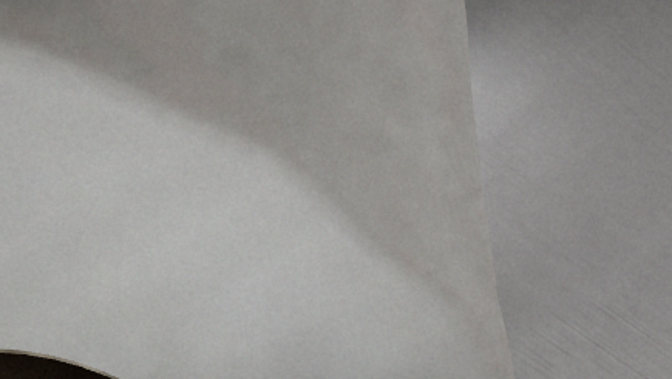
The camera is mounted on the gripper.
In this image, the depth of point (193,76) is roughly 0.08 metres.
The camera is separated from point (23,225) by 0.08 metres.
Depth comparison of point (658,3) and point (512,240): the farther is point (512,240).
